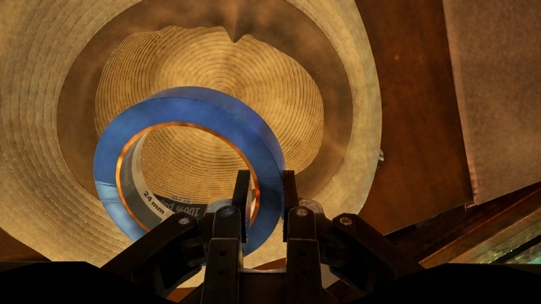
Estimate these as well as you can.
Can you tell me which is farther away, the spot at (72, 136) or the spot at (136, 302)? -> The spot at (72, 136)
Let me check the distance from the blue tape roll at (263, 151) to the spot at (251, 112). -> 1.0 in
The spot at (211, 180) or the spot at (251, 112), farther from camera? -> The spot at (211, 180)
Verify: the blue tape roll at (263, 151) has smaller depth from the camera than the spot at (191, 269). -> No
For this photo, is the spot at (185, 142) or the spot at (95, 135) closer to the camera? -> The spot at (95, 135)
